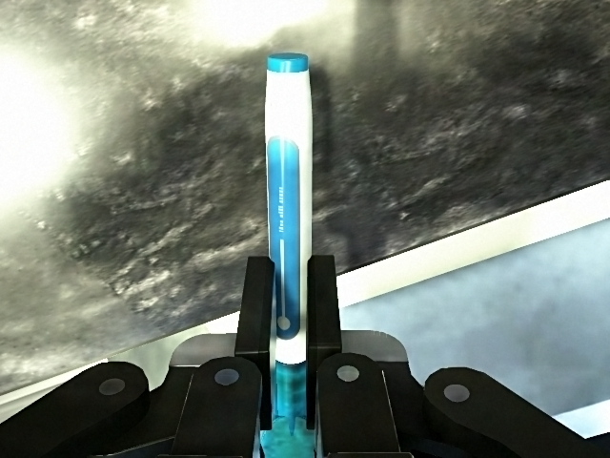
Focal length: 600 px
Question: Estimate the distance between the camera and the surface at (391,128). In cm, please.
Answer: 16.4 centimetres.

Question: Camera distance of the surface at (44,86), in cm?
Answer: 15.9 centimetres.

Question: distance between the surface at (248,229) and the surface at (551,163), in cm?
Answer: 8.9 centimetres.

Question: Estimate depth: the surface at (476,428). In cm, please.
Answer: 9.1 centimetres.

